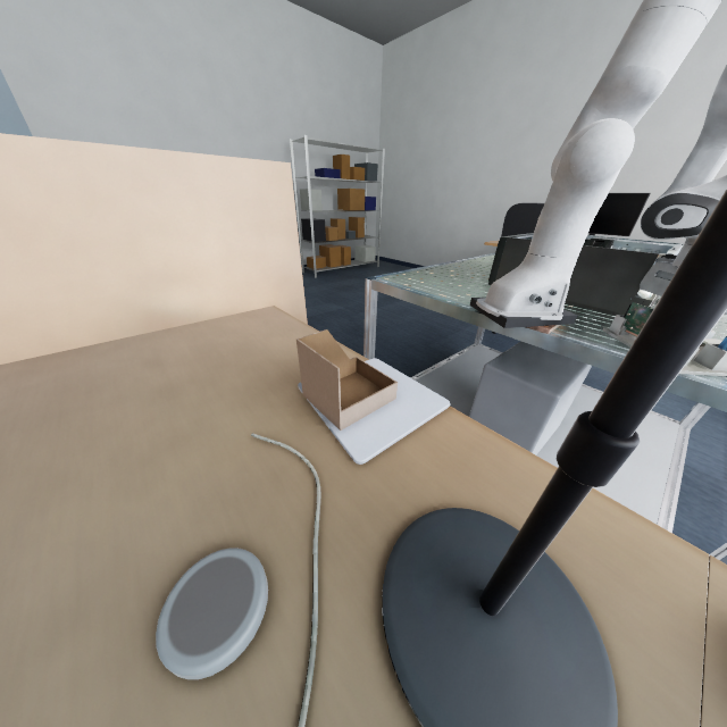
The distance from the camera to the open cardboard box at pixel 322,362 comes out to 44.1 centimeters.
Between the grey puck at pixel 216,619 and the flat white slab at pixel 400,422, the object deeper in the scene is the flat white slab.
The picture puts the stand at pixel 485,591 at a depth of 25.3 centimeters.
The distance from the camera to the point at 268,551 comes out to 31.8 centimeters.
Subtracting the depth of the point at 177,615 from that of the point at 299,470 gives 16.1 centimeters.
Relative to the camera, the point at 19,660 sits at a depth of 24.1 centimeters.
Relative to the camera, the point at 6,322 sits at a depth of 63.3 centimeters.
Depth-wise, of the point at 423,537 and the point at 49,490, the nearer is the point at 423,537.
